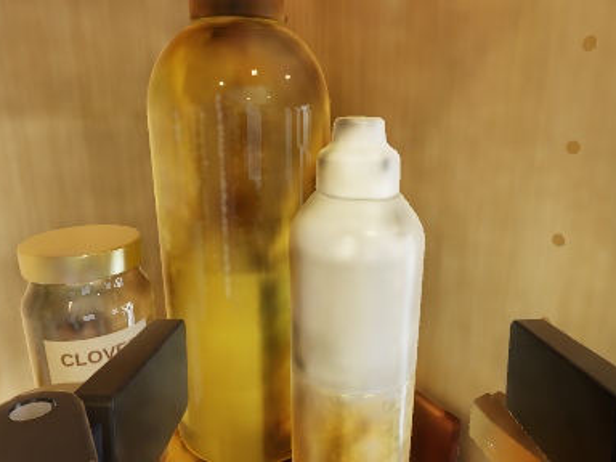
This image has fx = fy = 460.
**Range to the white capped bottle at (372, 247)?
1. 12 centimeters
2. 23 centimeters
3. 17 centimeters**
3

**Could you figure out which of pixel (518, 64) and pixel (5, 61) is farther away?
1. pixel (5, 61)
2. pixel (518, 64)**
1

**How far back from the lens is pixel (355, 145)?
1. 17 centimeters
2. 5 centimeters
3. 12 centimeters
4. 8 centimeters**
1

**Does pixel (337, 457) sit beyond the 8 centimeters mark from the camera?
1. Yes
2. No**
1

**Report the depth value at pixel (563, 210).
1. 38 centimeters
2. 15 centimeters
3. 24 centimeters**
2

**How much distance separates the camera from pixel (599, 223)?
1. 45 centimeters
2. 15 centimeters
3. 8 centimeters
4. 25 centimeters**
2

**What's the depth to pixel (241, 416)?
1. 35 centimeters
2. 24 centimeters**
2

